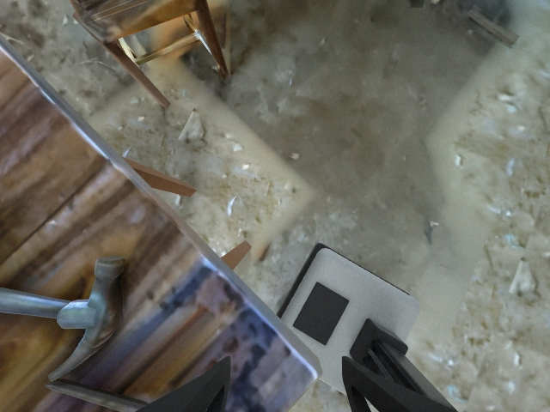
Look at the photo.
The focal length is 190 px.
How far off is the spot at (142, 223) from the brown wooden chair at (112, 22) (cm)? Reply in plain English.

Close to 78.4 centimetres.

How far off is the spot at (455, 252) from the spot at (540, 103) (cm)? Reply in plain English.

Close to 93.6 centimetres.

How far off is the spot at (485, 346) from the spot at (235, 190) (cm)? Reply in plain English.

Close to 146.2 centimetres.

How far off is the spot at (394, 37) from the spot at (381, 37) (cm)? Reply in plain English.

Close to 6.6 centimetres.

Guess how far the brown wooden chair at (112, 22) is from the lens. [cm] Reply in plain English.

60.2 centimetres, roughly.

